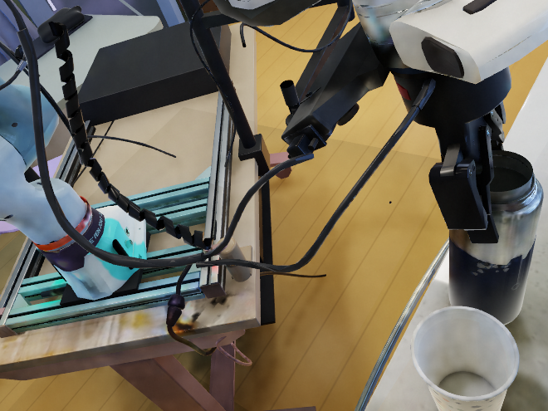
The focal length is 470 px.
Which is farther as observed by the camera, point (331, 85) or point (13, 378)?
point (13, 378)

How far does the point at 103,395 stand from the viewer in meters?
1.683

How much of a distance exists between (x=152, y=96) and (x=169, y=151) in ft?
0.813

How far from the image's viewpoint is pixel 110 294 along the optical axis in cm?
91.4

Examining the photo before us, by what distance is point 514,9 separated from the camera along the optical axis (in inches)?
9.86

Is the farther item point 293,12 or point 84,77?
point 84,77

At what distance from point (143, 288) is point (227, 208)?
0.807ft

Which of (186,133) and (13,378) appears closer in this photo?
(13,378)

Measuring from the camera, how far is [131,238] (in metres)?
0.982

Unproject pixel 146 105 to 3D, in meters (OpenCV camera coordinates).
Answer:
(-0.388, -0.306, 1.431)

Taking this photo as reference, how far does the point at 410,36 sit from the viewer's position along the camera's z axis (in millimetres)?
283

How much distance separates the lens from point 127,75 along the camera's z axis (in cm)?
145.3

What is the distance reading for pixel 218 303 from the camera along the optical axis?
34.59 inches

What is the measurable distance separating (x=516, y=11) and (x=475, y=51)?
0.031 m

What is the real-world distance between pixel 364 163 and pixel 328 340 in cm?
85.9

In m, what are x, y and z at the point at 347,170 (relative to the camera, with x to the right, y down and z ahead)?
(0.329, -0.156, 2.114)

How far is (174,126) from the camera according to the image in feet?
4.406
